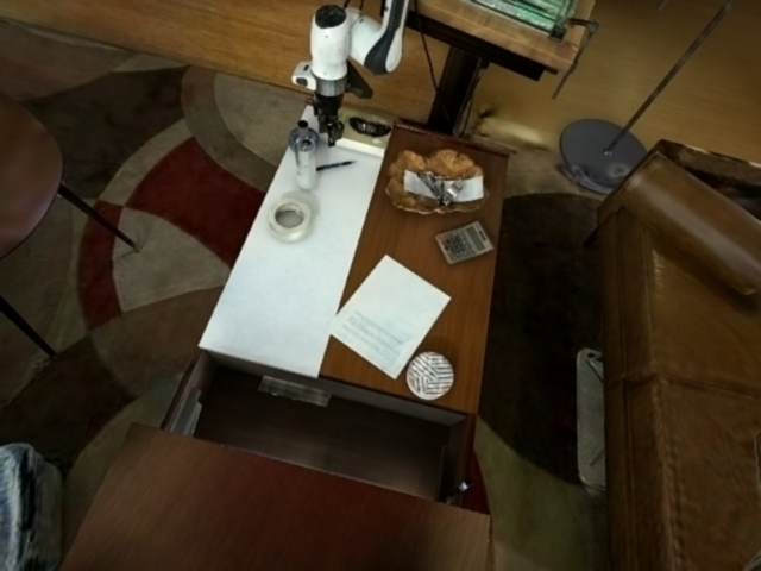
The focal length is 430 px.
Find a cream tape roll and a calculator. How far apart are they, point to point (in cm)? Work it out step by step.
Cream tape roll: at (283, 230), depth ≈ 114.6 cm
Calculator: at (471, 242), depth ≈ 123.4 cm
Offset across the image ≈ 52.3 cm
Depth offset = 123.4 - 114.6 = 8.8 cm
Distance = √(offset across the image² + depth offset²) = √(52.3² + 8.8²) = 53.0 cm
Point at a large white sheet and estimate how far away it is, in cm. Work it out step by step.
Location: (297, 277)
Opposite edges: (252, 225), (349, 269)
Size in the image = √((349 - 252)² + (269 - 225)²) = 107 px
Real size ≈ 29.8 cm
Depth = focal length × real size / size in the image = 430 × 29.8 / 107 = 119.8 cm
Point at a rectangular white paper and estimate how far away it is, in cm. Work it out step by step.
Location: (400, 319)
Opposite edges: (355, 291), (423, 338)
Size in the image = √((423 - 355)² + (338 - 291)²) = 83 px
Real size ≈ 21.5 cm
Depth = focal length × real size / size in the image = 430 × 21.5 / 83 = 111.4 cm
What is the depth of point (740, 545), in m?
0.967
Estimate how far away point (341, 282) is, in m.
1.141
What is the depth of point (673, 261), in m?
1.313
